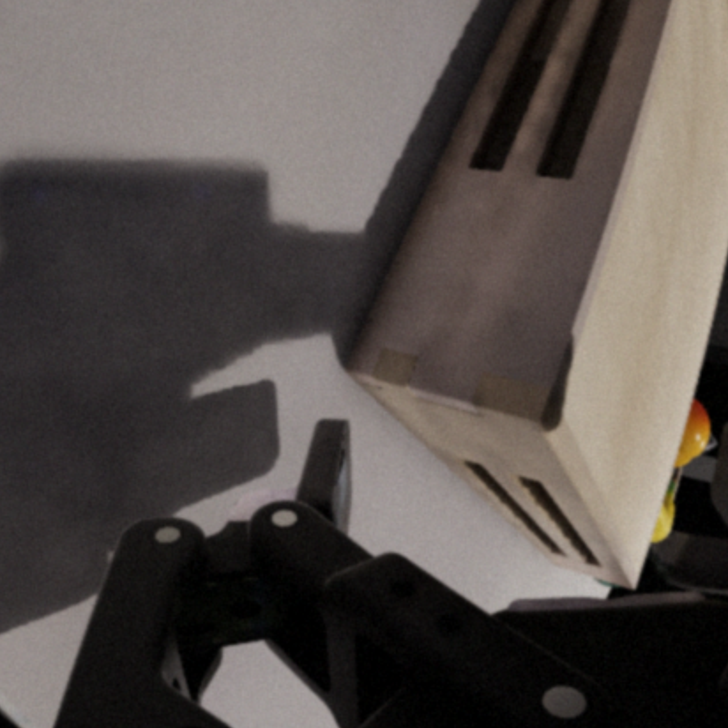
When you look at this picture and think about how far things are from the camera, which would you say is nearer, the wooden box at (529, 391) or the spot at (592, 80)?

The wooden box at (529, 391)

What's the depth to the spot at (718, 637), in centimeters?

Approximately 8.6 cm

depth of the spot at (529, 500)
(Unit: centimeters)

Approximately 25.0 cm

